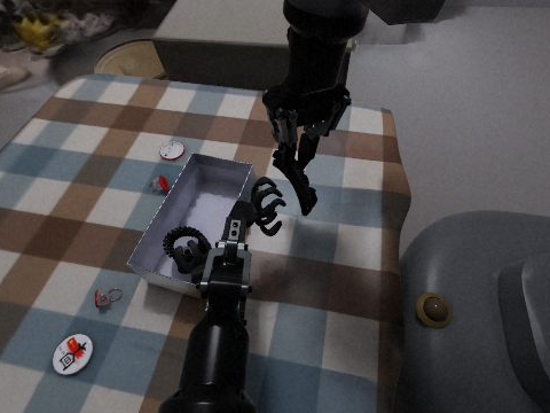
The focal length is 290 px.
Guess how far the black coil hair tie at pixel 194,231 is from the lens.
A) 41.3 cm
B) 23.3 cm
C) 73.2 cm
A
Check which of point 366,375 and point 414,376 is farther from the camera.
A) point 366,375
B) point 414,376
B
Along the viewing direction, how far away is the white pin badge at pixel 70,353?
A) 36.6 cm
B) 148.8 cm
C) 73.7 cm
A
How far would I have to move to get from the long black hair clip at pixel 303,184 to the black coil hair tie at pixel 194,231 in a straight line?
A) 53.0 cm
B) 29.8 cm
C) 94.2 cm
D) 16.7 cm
D
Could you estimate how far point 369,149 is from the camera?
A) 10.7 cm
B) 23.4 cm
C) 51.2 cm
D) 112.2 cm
C
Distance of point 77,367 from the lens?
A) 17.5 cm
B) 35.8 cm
B
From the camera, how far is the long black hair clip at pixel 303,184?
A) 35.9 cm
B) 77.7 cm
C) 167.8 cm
A
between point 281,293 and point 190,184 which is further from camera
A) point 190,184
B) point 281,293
A
